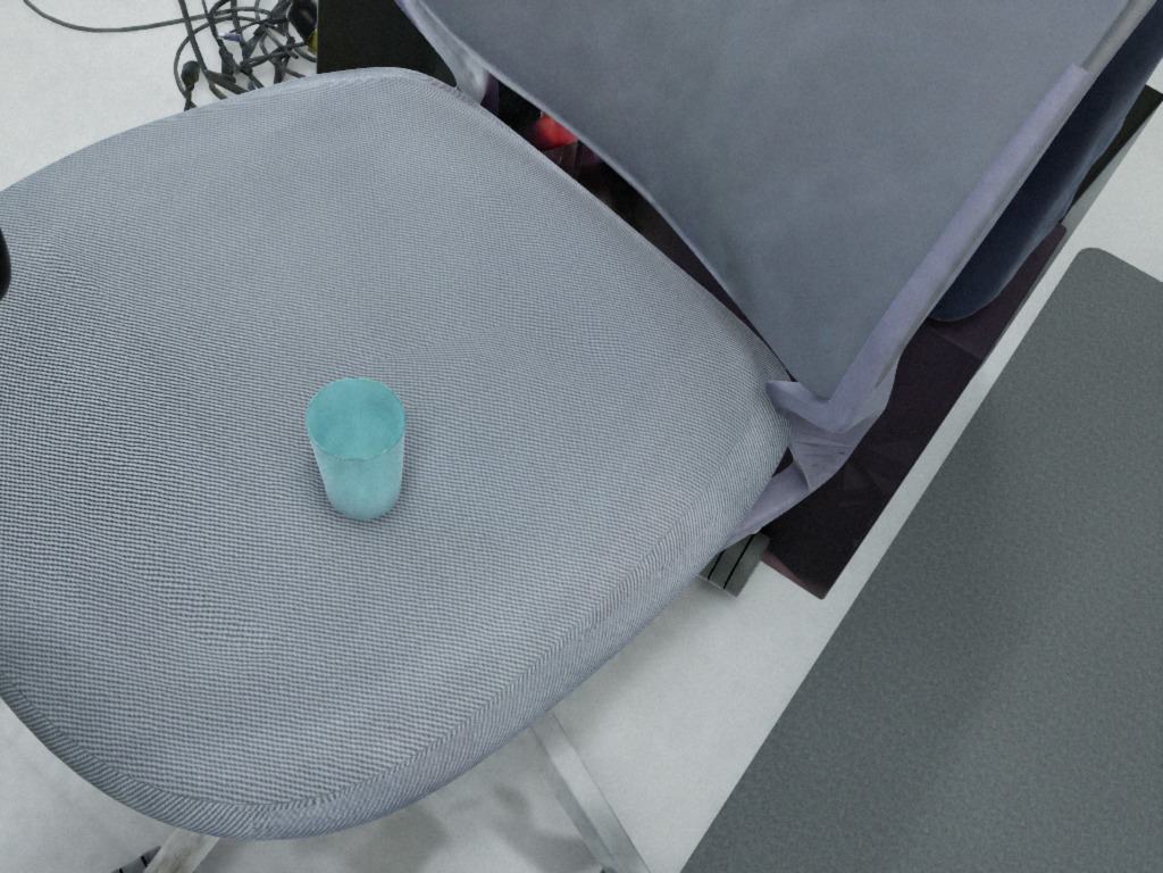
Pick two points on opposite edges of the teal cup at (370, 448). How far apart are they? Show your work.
Physical size ≈ 4.4 cm
Edges: (312, 448), (404, 448)
Size in the image = 404 − 312 = 92 px
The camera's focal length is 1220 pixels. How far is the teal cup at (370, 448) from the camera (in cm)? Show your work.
Depth = focal length × physical size / size in the image = 1220 × 4.4 / 92 = 58.3 cm
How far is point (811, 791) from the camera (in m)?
1.073
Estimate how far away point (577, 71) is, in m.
0.751
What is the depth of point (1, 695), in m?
0.594
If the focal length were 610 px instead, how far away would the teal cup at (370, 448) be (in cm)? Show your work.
Depth = focal length × physical size / size in the image = 610 × 4.4 / 92 = 29.2 cm
